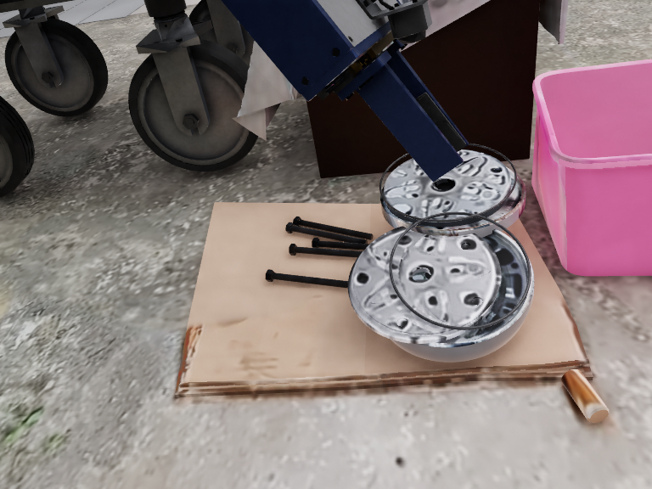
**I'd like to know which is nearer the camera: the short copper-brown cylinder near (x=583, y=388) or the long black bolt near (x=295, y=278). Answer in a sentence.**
The short copper-brown cylinder sits closer.

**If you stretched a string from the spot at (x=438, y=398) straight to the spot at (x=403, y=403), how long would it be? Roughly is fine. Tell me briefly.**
About 3 cm.

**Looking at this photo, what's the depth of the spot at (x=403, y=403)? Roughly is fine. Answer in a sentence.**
It's 42 cm away.

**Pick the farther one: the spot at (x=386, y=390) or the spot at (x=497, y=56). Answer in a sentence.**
The spot at (x=497, y=56) is further away.

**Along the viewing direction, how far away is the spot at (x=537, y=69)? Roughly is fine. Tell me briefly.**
Around 92 cm.

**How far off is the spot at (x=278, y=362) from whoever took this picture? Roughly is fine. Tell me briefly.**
Estimated at 47 cm.

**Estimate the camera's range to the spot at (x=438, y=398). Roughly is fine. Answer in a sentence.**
The camera is 42 cm from the spot at (x=438, y=398).

